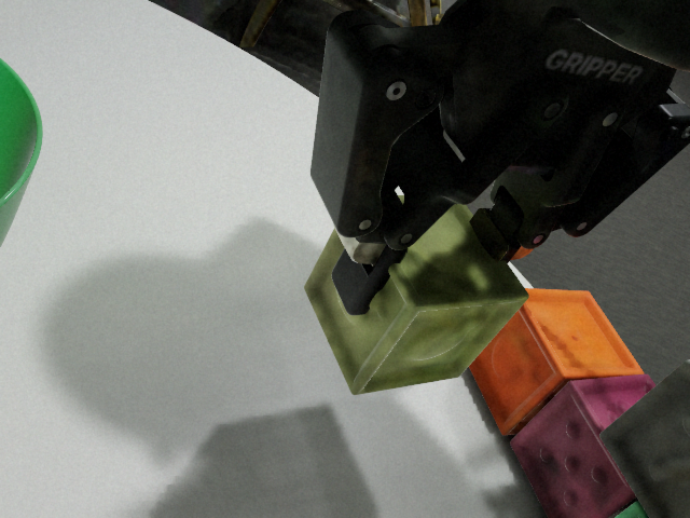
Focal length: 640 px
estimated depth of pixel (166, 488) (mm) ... 243
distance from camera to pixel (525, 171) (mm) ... 204
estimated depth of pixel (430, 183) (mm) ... 192
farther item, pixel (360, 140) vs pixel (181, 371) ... pixel (181, 371)
